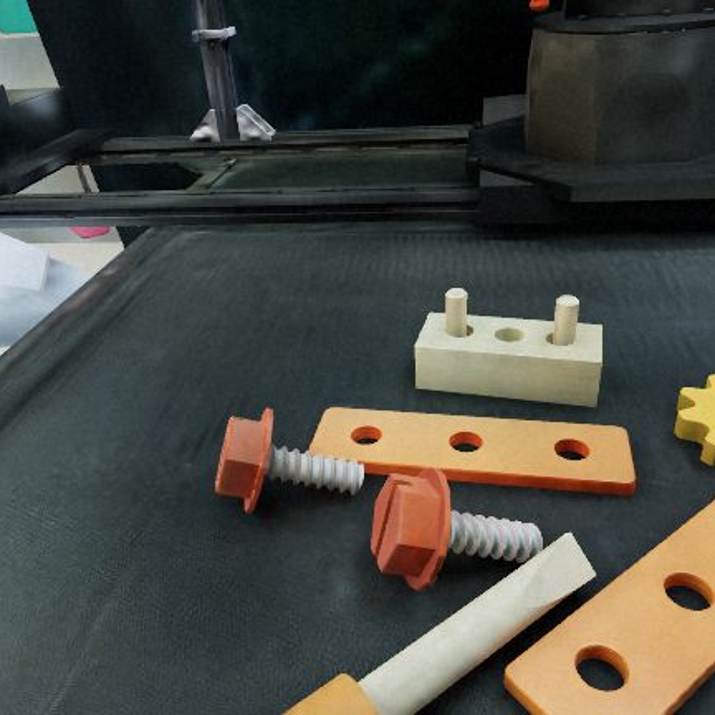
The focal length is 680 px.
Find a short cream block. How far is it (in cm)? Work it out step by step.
Pixel: (441, 355)
Edges: (420, 334), (602, 353)
Size in the image = √((602 - 420)² + (353 - 334)²) = 183 px
True size ≈ 7.0 cm
Distance = focal length · true size / size in the image = 680 · 7.0 / 183 = 26.0 cm
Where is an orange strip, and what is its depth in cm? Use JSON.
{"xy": [687, 651], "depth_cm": 16.7}
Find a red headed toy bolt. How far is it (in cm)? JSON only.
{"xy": [403, 510], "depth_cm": 18.1}
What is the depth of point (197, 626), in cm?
19.0
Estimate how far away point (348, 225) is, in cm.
46.0
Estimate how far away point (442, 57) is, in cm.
59.2
